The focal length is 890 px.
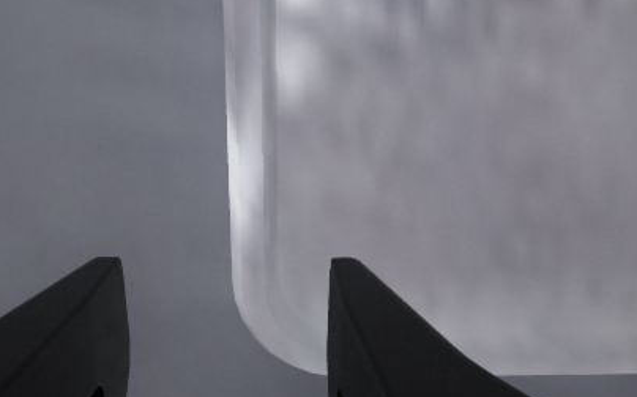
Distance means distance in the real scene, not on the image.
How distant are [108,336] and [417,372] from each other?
0.04 metres

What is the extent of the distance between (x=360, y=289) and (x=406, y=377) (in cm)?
2.3

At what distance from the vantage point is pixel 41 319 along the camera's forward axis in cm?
7.3

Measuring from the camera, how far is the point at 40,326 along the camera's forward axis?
7.1 cm

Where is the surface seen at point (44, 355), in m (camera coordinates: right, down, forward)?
(-0.021, 0.012, 0.067)

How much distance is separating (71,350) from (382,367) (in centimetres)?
2.7

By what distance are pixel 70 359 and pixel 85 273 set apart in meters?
0.01

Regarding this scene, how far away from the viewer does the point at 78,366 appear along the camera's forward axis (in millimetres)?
76

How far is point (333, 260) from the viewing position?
0.10m

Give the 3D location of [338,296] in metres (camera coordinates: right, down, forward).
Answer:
(0.002, 0.009, 0.085)

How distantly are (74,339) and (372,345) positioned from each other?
0.03 metres

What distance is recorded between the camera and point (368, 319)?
0.243 ft

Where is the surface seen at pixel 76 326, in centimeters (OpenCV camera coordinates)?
(-2.1, 1.1, 7.5)

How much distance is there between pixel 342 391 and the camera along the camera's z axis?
0.268 feet

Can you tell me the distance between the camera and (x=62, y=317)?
2.88 inches

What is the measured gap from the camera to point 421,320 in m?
0.07

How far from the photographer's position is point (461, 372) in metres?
0.06
